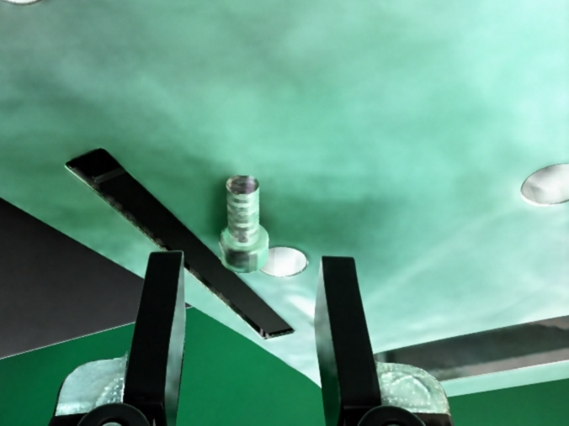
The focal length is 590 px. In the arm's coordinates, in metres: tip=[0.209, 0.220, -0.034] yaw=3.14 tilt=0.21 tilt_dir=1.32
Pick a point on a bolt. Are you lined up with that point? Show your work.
Bolt: at (241, 200)
Spot straight below the gripper: (251, 240)
Error right in the image ≈ -0.003 m
Error up in the image ≈ 0.013 m
Image right, in the arm's axes = (cos(yaw), sin(yaw)) = (cos(3.14), sin(3.14)) = (-1.000, 0.002)
Image up, in the arm's axes = (-sin(yaw), cos(yaw)) = (-0.002, -1.000)
Move = error right × image right + error up × image up = -0.003 × (-1.000, 0.002) + 0.013 × (-0.002, -1.000) = (0.003, -0.013) m
Goal = tip + move = (0.209, 0.220) + (0.003, -0.013) = (0.212, 0.207) m
Distance to move = √(0.003² + (-0.013)²) = 0.013 m
Lined up (within 0.02 m)? 0.013 < 0.02, so yes
